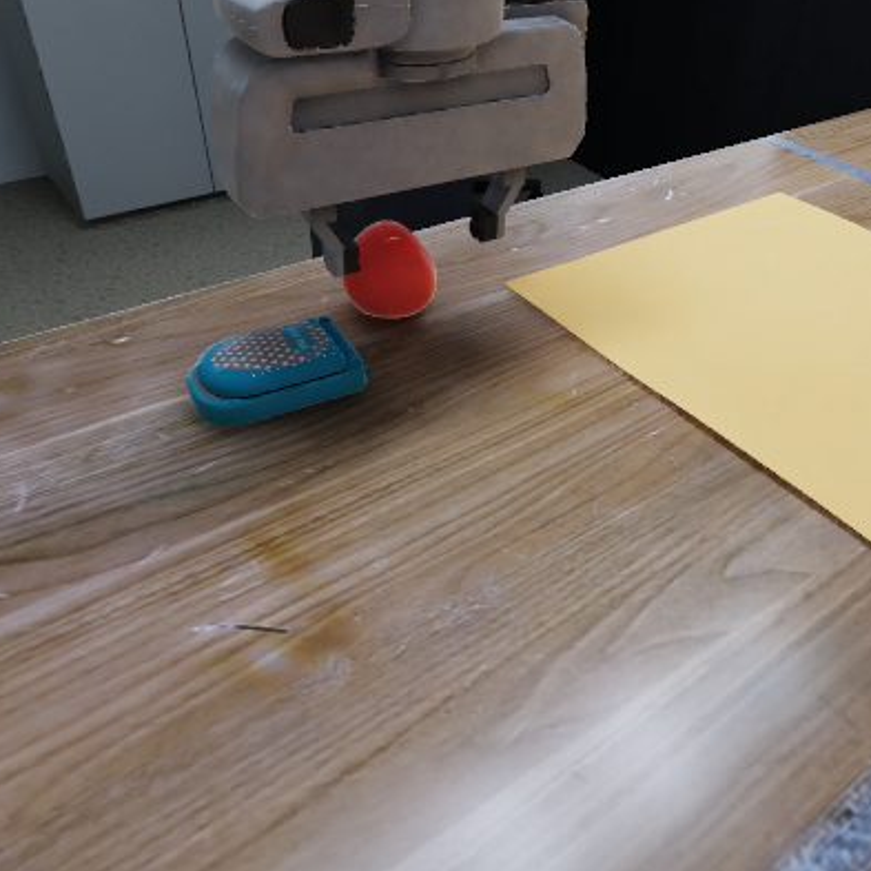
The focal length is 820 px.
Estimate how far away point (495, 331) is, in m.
0.516
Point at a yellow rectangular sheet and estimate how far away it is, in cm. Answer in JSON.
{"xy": [834, 320], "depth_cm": 54.0}
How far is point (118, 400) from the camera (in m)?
0.446
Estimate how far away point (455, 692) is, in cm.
31.4
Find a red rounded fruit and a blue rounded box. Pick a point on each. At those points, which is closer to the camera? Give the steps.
Red rounded fruit: pixel (395, 284), depth ≈ 49.0 cm
Blue rounded box: pixel (291, 377), depth ≈ 43.1 cm
Depths: 43.1 < 49.0
Answer: blue rounded box
